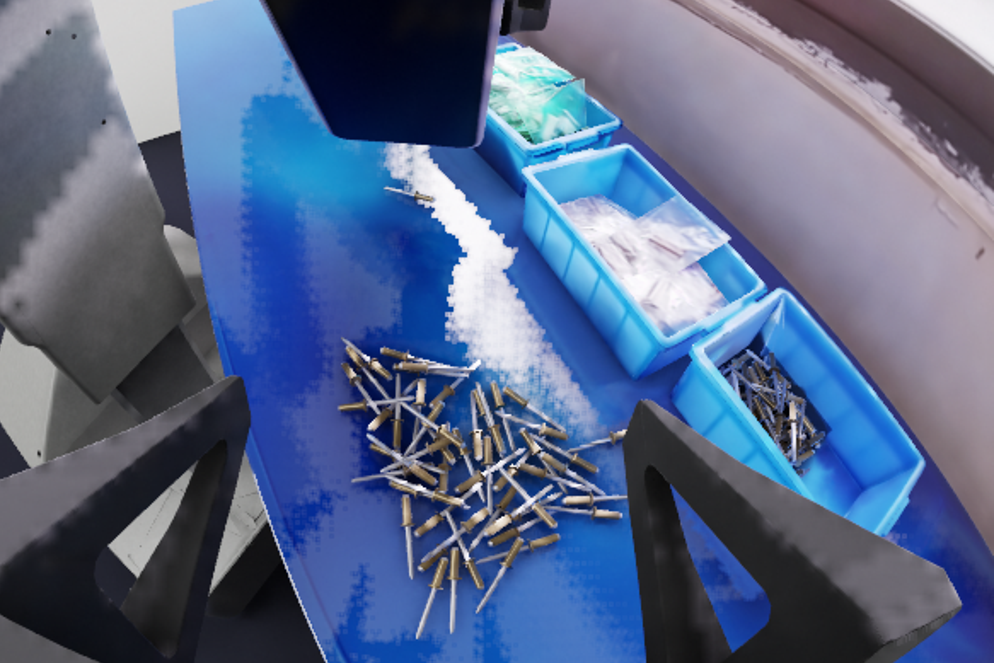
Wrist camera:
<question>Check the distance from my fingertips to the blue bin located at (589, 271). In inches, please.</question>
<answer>approximately 8.1 inches</answer>
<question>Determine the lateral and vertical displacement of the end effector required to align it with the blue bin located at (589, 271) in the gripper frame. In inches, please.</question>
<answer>3.2 inches to the right / 2.4 inches down</answer>
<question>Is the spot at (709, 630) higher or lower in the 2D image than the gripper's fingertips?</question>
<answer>lower</answer>
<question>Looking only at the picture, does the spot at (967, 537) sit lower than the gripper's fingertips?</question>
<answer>yes</answer>
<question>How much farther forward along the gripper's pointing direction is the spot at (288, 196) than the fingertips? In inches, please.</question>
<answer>approximately 10.6 inches</answer>
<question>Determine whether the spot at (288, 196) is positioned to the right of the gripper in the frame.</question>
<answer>no</answer>
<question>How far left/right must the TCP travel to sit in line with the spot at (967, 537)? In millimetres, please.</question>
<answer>371 millimetres to the right</answer>
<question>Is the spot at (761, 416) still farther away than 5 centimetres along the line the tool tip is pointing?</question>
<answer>yes</answer>
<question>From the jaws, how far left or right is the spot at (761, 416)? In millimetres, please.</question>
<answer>181 millimetres to the right</answer>
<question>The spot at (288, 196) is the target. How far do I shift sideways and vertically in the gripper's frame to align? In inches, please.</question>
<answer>4.8 inches to the left / 1.9 inches down</answer>
